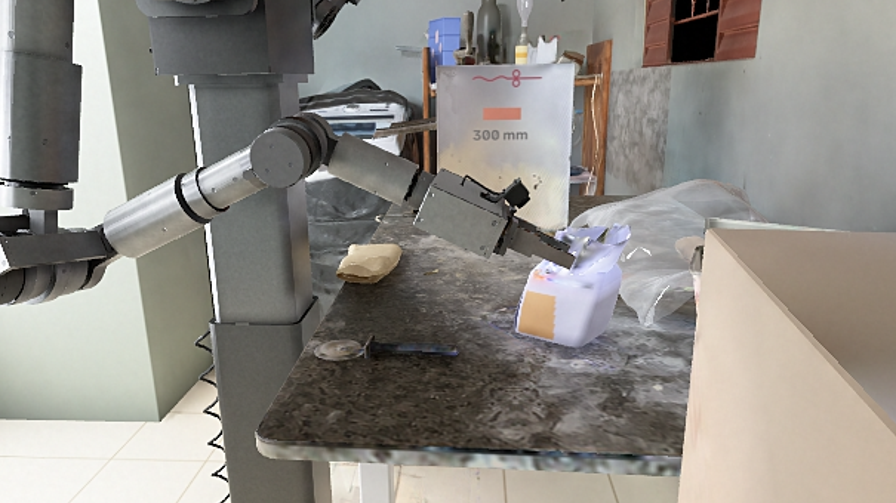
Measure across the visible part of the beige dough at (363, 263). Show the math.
Real span ~ 10.7 cm
Edges: (340, 263), (396, 263)
Span in pixels = 396 - 340 = 56 px
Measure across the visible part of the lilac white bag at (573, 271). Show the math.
Real span ~ 17.5 cm
Edges: (556, 343), (585, 227)
Span in pixels = sqrt((585 - 556)**2 + (343 - 227)**2) = 120 px
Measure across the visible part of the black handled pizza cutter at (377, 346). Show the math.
Real span ~ 17.7 cm
Edges: (315, 349), (443, 343)
Span in pixels = sqrt((443 - 315)**2 + (349 - 343)**2) = 128 px
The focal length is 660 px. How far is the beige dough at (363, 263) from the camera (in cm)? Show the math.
Distance from the camera = focal length * real span / span in pixels = 660 * 10.7 / 56 = 126.1 cm
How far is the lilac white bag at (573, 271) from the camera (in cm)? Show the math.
Distance from the camera = focal length * real span / span in pixels = 660 * 17.5 / 120 = 96.2 cm
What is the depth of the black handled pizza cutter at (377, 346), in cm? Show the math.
Distance from the camera = focal length * real span / span in pixels = 660 * 17.7 / 128 = 91.3 cm
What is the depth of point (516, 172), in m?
1.523
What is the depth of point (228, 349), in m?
1.127
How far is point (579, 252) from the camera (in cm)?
87.4
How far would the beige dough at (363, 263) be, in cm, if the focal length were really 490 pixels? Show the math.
Distance from the camera = focal length * real span / span in pixels = 490 * 10.7 / 56 = 93.6 cm
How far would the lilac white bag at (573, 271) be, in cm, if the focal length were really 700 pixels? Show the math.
Distance from the camera = focal length * real span / span in pixels = 700 * 17.5 / 120 = 102.1 cm
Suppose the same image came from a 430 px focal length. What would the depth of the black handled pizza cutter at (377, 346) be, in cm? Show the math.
Distance from the camera = focal length * real span / span in pixels = 430 * 17.7 / 128 = 59.5 cm
